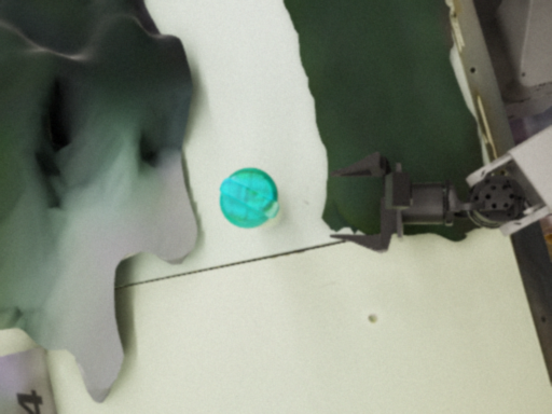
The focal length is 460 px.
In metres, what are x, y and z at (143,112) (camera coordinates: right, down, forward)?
(-0.219, -0.156, 0.754)

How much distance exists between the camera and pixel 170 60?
78.9 cm

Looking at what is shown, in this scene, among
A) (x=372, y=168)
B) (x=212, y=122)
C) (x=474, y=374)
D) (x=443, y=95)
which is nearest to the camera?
(x=372, y=168)

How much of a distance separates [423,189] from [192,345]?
448mm

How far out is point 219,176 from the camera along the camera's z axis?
2.622ft

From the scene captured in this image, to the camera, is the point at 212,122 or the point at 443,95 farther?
the point at 212,122

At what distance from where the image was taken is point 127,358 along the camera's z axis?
2.530 ft

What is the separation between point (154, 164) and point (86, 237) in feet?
0.54

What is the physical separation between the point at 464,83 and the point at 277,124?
322 millimetres

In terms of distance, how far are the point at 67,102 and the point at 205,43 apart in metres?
0.27

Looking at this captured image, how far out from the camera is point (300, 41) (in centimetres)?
80.6

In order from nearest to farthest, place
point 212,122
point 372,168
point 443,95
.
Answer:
1. point 372,168
2. point 443,95
3. point 212,122

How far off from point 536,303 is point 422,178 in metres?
0.26

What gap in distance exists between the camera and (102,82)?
0.75m

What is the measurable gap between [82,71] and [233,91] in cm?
25.3

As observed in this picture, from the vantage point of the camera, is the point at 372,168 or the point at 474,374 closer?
the point at 372,168

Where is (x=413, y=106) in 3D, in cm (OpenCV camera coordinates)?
(22.9, -16.8, 75.9)

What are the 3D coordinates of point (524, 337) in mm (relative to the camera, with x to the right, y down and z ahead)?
(380, 200, 696)

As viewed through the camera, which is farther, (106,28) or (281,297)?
(106,28)

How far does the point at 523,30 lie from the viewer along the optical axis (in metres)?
1.18

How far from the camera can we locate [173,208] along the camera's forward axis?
775 mm

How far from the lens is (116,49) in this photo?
78.9 centimetres

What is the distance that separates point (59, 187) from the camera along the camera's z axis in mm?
745
